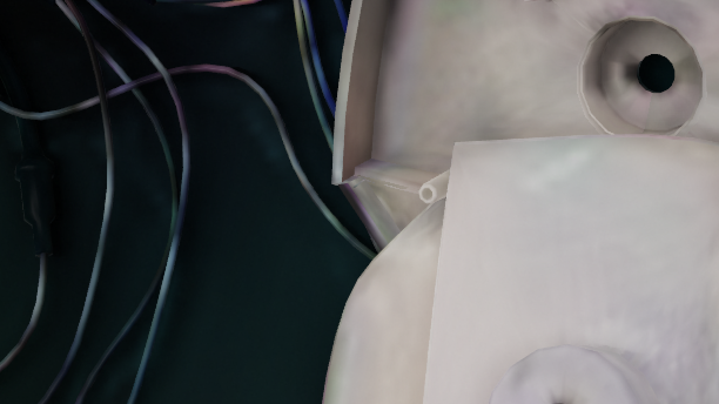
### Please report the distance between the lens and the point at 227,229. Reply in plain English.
Seen from the camera, the point at 227,229 lies at a depth of 57.4 cm.

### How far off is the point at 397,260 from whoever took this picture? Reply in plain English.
The estimated depth of the point at 397,260 from the camera is 52.0 cm.

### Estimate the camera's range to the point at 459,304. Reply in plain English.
The camera sees the point at 459,304 at a depth of 49.9 cm.

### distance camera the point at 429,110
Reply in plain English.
The distance from the camera to the point at 429,110 is 54.8 cm.

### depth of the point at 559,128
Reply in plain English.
Measured from the camera, the point at 559,128 is 54.1 cm away.

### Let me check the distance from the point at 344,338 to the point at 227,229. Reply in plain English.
The actual distance between the point at 344,338 and the point at 227,229 is close to 6.2 cm.

